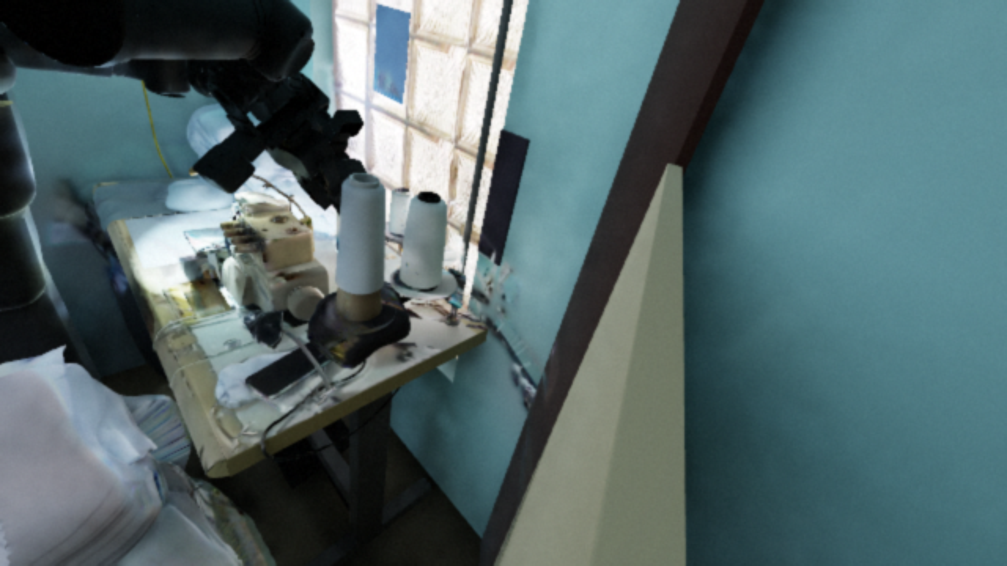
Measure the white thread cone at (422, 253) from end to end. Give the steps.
Real span ≈ 17.7 cm
Edge pixels: (418, 292), (429, 192)
Apparent span = √((429 - 418)² + (292 - 192)²) = 101 px
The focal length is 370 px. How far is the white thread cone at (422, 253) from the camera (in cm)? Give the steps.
Distance from the camera = focal length × real span / apparent span = 370 × 17.7 / 101 = 64.8 cm
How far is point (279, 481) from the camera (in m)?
1.19
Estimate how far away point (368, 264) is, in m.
0.53
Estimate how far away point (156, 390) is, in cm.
135.4
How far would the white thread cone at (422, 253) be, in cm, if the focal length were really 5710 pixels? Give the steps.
Distance from the camera = focal length × real span / apparent span = 5710 × 17.7 / 101 = 1000.7 cm
